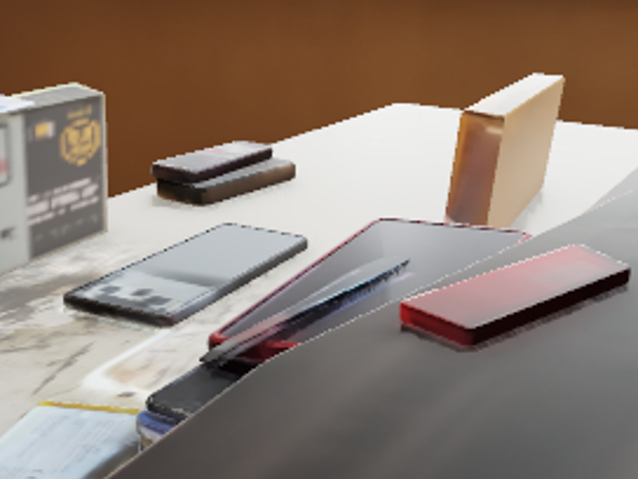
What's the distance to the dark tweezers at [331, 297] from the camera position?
about 13.9 inches
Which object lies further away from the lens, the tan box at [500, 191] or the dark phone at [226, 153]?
the dark phone
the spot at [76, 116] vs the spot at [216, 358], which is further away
the spot at [76, 116]
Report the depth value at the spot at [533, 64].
about 49.4 inches
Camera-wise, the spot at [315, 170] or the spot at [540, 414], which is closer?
the spot at [540, 414]
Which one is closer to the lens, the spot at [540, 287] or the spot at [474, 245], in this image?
the spot at [540, 287]
